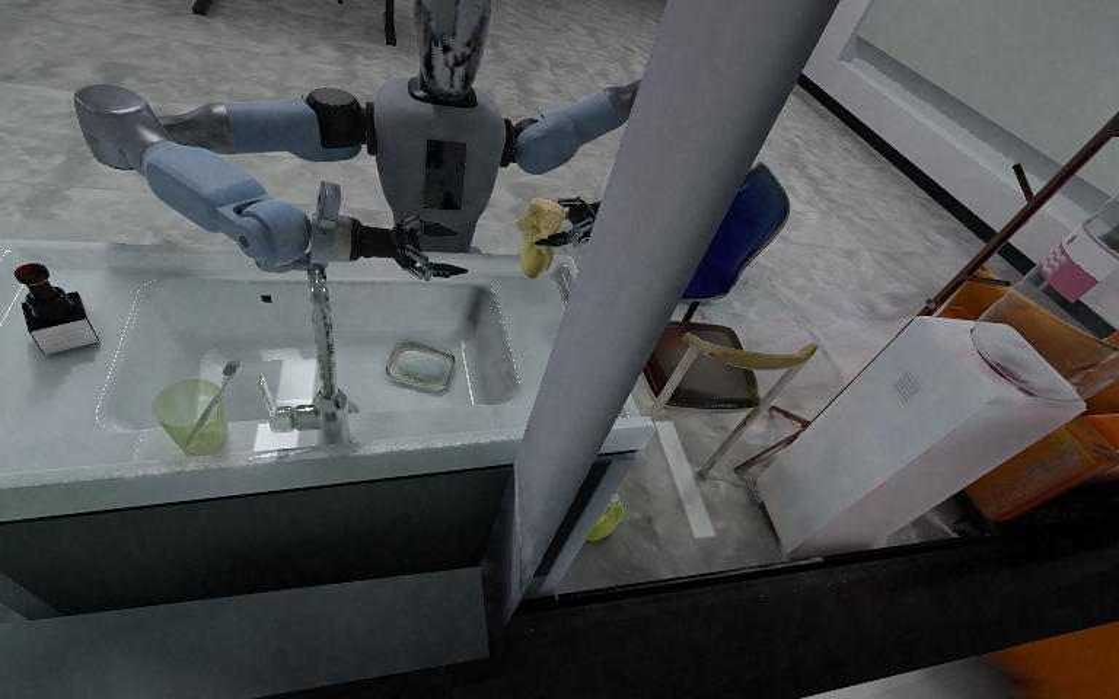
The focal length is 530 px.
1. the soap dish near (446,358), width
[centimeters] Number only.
13.0
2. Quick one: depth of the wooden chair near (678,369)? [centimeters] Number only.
141.3
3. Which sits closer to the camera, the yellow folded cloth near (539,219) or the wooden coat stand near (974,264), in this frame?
yellow folded cloth
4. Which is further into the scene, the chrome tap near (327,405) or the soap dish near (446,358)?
soap dish
